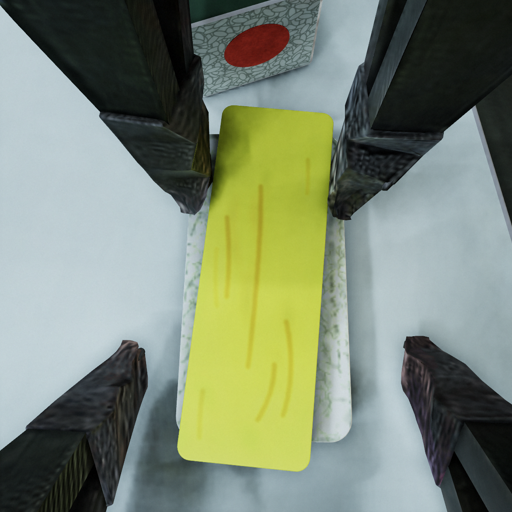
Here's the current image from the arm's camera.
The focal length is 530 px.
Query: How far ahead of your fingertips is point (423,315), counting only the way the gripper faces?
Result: Roughly 0.018m ahead of the tips.
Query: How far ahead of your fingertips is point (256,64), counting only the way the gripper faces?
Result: Roughly 0.072m ahead of the tips.
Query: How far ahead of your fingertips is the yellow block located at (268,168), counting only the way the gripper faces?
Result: Roughly 0.020m ahead of the tips.
